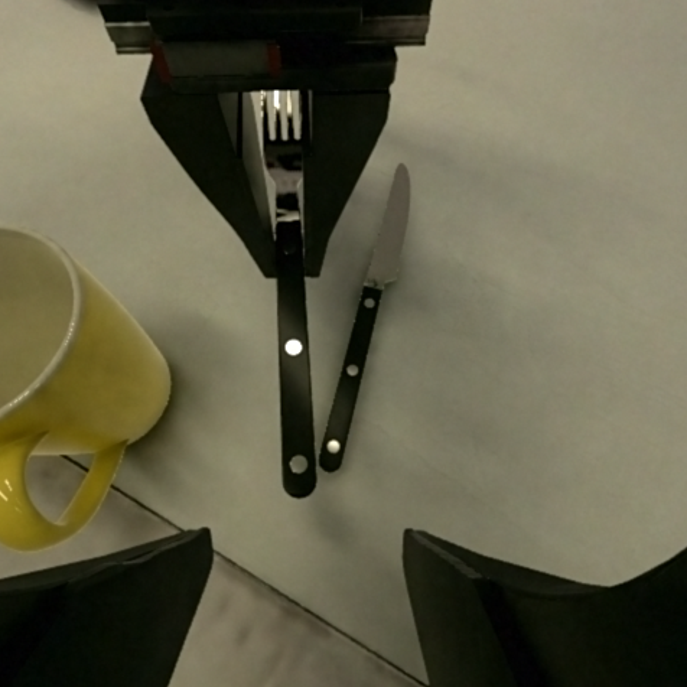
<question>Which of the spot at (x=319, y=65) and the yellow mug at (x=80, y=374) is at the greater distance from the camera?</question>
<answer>It's the yellow mug at (x=80, y=374).</answer>
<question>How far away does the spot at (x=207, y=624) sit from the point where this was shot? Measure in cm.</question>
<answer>Roughly 17.2 cm from the viewpoint.</answer>
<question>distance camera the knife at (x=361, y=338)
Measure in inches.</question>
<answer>I'd say 9.0 in.</answer>
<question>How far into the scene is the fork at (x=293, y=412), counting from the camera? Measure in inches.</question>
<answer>About 5.7 in.</answer>
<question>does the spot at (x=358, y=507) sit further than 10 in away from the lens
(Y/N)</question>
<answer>N</answer>
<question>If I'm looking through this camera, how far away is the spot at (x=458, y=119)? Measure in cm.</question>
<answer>The camera is 31.2 cm from the spot at (x=458, y=119).</answer>
